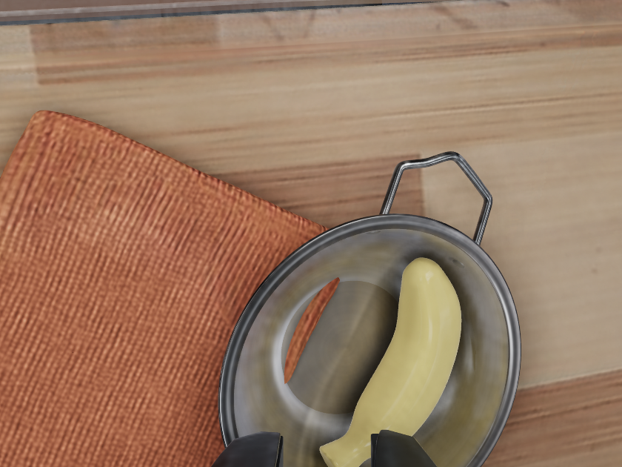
measured depth of the yellow banana at (435, 312) (millimetres) = 199
line length the spot at pixel (166, 140) to the yellow banana at (435, 312) (millimetres) = 99
3D distance between the spot at pixel (526, 104) and the spot at pixel (505, 147) (millimetres) = 17
the spot at pixel (526, 104) depth (millimetres) = 225
the spot at pixel (155, 350) depth (from camera) (millimetres) = 201
the spot at pixel (363, 440) → the spot at pixel (269, 265) length (millimetres) = 63
